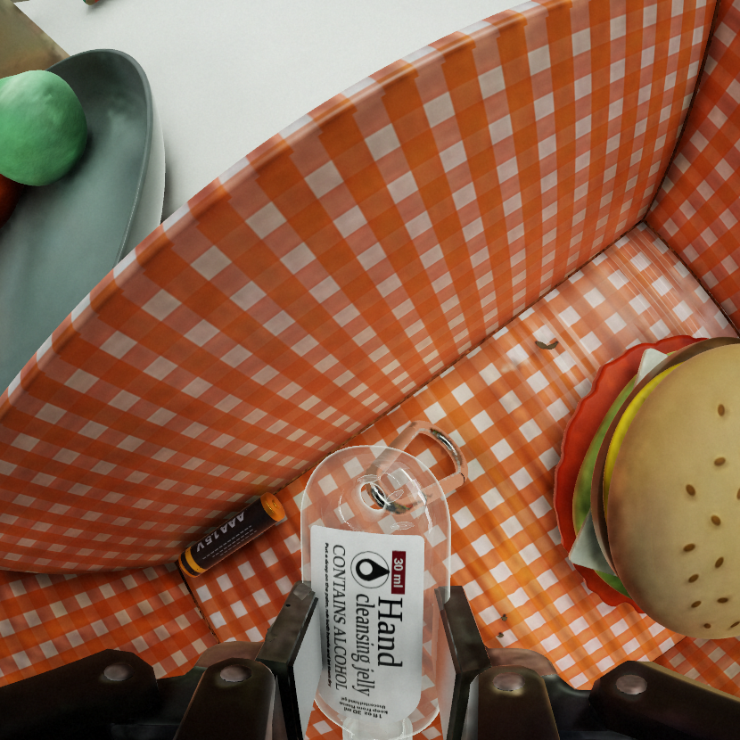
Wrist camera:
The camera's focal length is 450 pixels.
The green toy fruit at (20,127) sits 14.5cm from the camera.
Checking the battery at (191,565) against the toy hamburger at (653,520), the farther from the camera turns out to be the battery.
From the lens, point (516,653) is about 6.8cm away.
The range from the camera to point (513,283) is 11.6cm.
